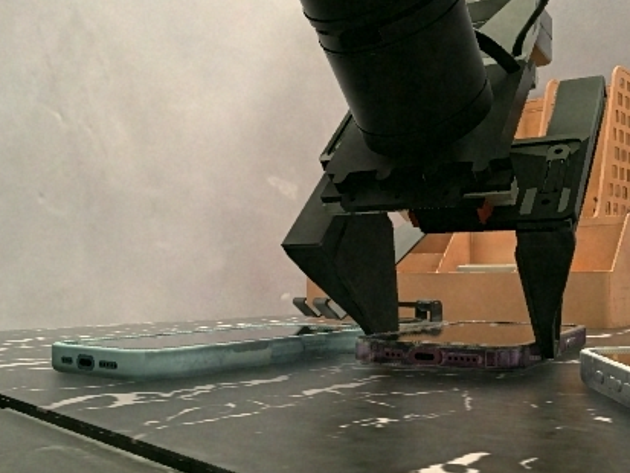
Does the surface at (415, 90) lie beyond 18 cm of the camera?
Yes
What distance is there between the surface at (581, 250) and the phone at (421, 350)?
approx 35.1 cm
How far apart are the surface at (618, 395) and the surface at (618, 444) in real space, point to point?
About 4.9 cm, straight-line.
